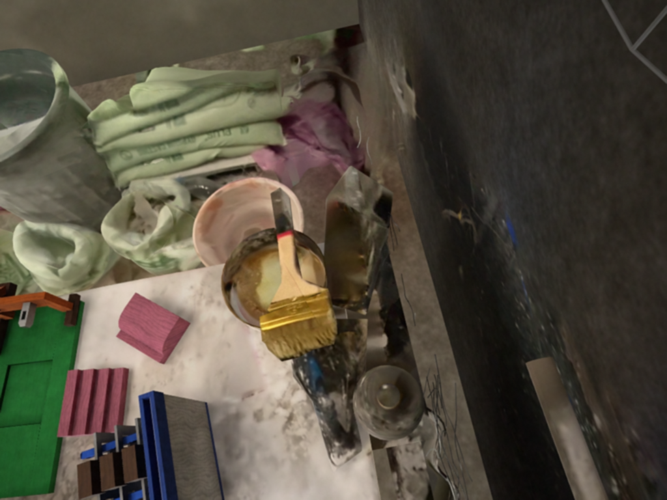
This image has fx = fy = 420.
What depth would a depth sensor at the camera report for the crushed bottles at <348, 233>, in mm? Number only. 647
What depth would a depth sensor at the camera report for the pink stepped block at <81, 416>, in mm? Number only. 596
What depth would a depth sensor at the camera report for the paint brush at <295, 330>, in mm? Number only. 541
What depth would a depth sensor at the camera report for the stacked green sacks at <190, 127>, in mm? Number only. 1395
